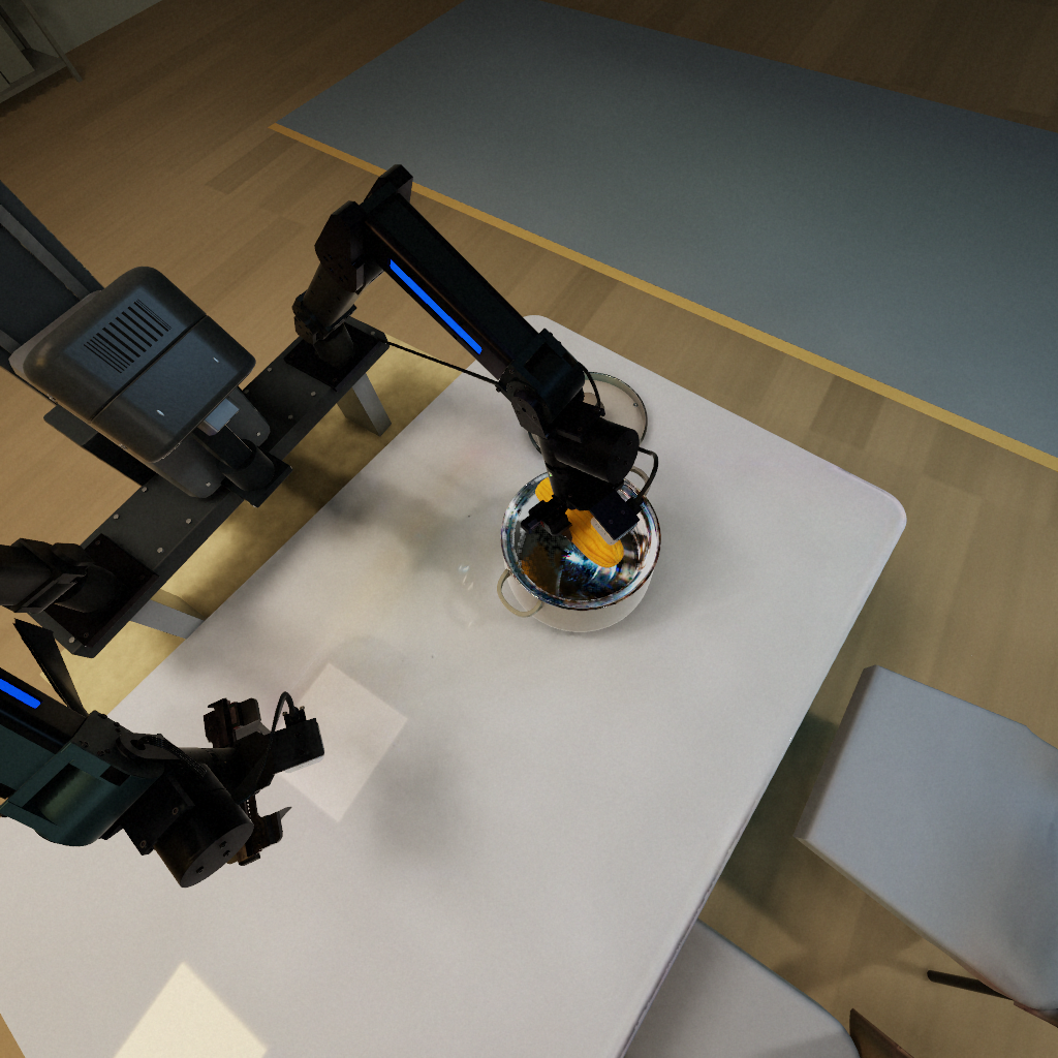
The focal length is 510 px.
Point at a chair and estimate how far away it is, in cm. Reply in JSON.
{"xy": [913, 812], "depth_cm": 93.8}
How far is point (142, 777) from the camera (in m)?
0.388
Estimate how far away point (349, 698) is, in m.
0.816
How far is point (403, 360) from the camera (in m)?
1.152
